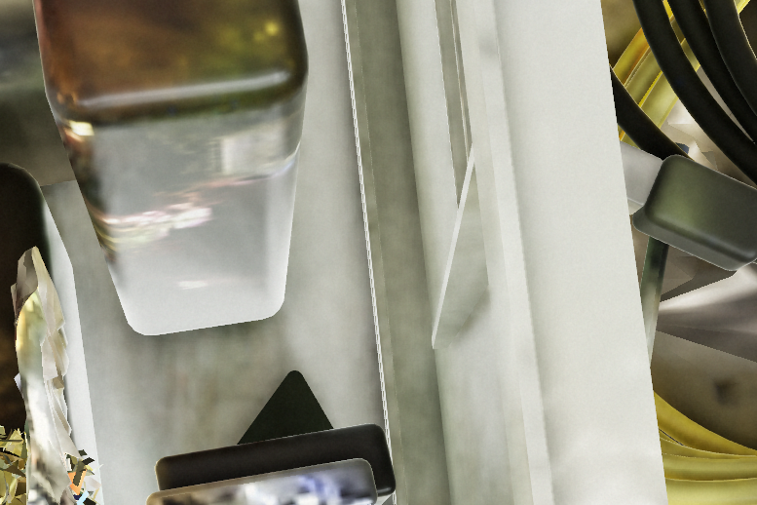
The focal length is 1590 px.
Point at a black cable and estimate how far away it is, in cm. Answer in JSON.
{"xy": [732, 59], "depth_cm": 25.0}
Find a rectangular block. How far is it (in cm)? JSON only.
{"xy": [202, 245], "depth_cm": 29.9}
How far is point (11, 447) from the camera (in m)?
0.242
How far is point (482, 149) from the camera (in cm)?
20.9
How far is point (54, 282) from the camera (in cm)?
31.2
